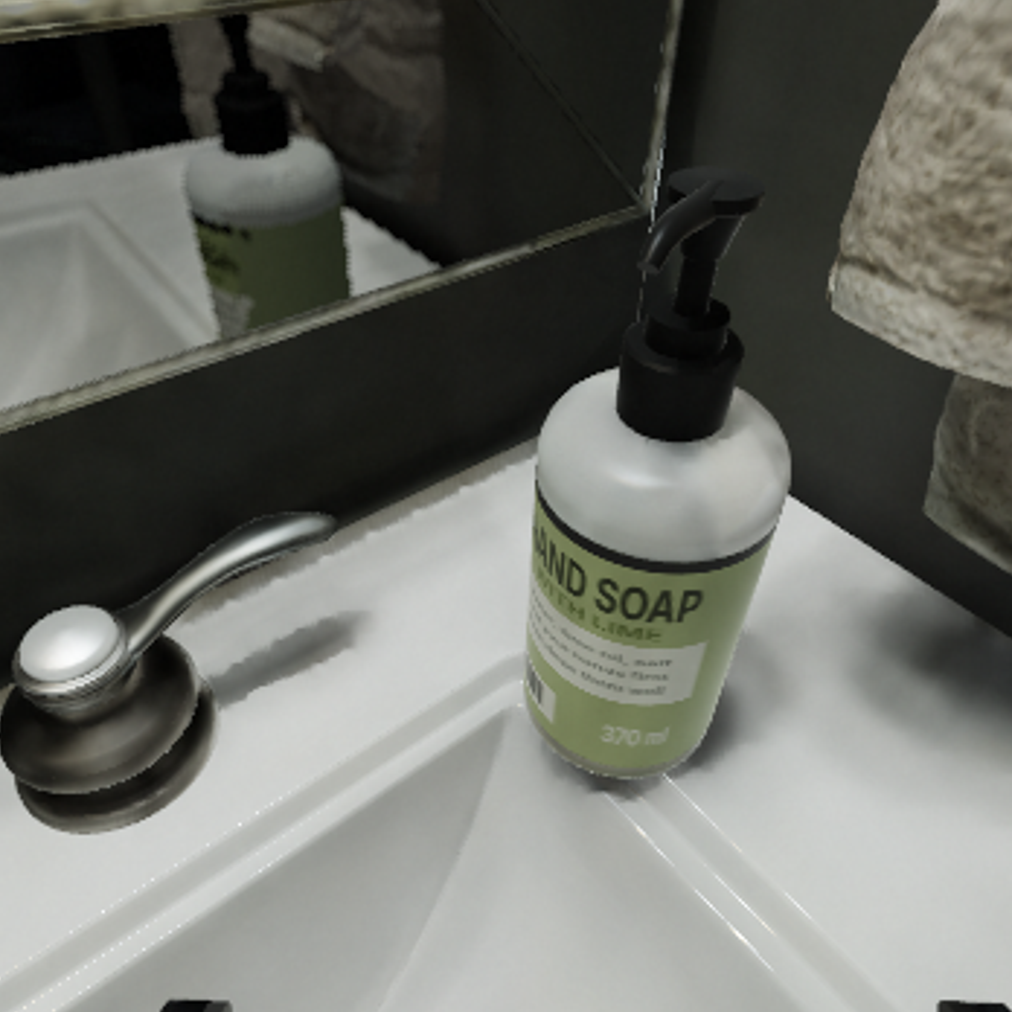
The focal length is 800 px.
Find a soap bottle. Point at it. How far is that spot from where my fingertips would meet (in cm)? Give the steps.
Where the fingertips would meet: pixel (575, 1007), depth: about 11.0 cm
Soap bottle: pixel (676, 551), depth: about 19.3 cm
Forward = object depth - fingertip depth = 19.3 - 11.0 = 8.3 cm
Right of the fingertips: about 3.2 cm
Down from the fingertips: about -5.6 cm
Total distance = sqrt(forward^2 + right^2 + down^2) = sqrt(8.3^2 + 3.2^2 + (-5.6)^2) = 10.5 cm
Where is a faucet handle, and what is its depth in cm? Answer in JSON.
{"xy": [74, 649], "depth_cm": 23.1}
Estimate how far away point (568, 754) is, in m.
0.27
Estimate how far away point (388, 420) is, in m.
0.34
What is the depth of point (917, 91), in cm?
16.8
